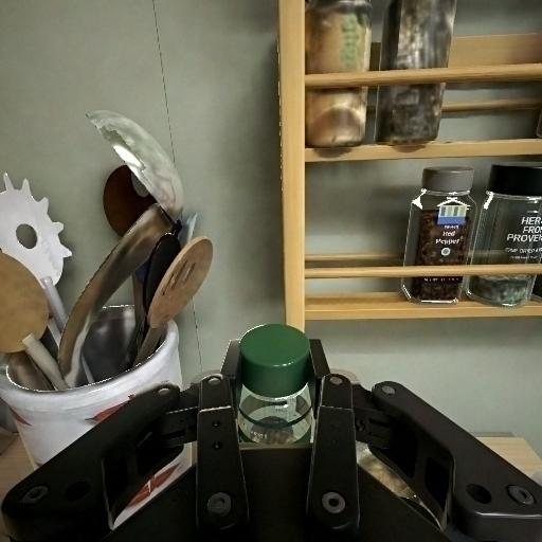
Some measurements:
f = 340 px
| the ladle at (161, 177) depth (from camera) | 22.7 cm |
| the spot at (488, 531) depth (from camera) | 7.9 cm |
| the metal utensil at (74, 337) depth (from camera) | 25.4 cm |
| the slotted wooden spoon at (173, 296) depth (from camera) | 26.2 cm |
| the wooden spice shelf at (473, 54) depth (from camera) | 26.8 cm |
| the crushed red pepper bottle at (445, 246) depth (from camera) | 26.2 cm |
